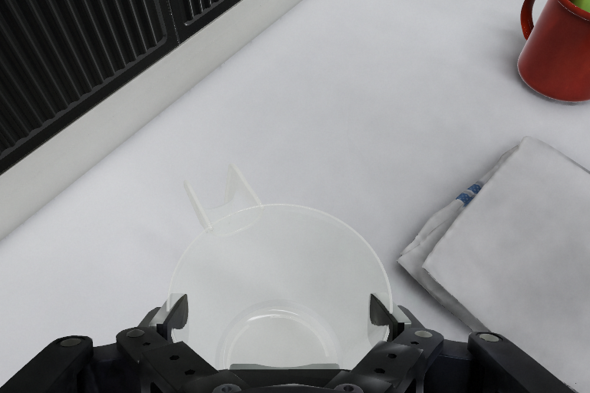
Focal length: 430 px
what correction lines the end effector up with the red mug at x=570, y=72? horizontal and vertical
Answer: 24.7 cm right and 13.1 cm up.
Please tell me the depth of the red mug at x=570, y=72 as seen from the camera.
Answer: 36.6 cm.
